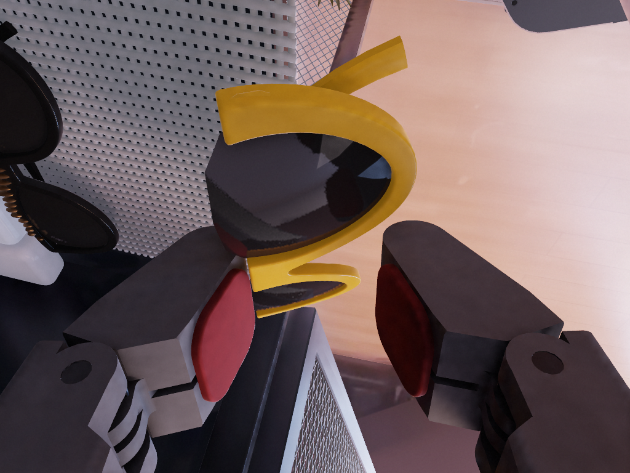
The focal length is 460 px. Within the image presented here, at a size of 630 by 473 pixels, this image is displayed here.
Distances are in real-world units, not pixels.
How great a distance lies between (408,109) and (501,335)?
5.429ft

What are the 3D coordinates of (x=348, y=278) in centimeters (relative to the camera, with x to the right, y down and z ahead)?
(1.1, 1.4, 15.8)

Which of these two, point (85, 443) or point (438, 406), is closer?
point (85, 443)

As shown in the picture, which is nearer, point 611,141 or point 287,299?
point 287,299

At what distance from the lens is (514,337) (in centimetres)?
9.9

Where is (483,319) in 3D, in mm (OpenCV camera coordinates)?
(39, 19, 105)

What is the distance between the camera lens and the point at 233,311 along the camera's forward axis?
12.5 centimetres

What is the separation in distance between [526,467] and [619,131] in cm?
182.6

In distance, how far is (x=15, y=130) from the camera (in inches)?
7.32

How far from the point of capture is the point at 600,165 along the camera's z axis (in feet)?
5.511

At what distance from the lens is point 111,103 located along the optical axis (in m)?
0.187

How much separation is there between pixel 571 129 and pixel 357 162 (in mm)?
1769

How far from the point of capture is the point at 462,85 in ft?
5.069

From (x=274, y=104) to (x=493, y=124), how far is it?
1.729 m

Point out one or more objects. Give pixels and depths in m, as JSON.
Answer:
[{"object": "white perforated panel", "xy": [277, 40], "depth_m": 0.148}, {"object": "mesh cabinet door", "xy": [275, 438], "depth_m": 0.236}, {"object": "yellow framed sunglasses", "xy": [307, 162], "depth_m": 0.088}, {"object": "black cat eye sunglasses", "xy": [35, 140], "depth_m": 0.190}]

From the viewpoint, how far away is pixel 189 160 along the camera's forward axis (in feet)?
0.663

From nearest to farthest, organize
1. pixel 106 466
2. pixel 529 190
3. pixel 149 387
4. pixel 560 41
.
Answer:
pixel 106 466 < pixel 149 387 < pixel 560 41 < pixel 529 190

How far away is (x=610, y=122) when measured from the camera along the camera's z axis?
1539 millimetres
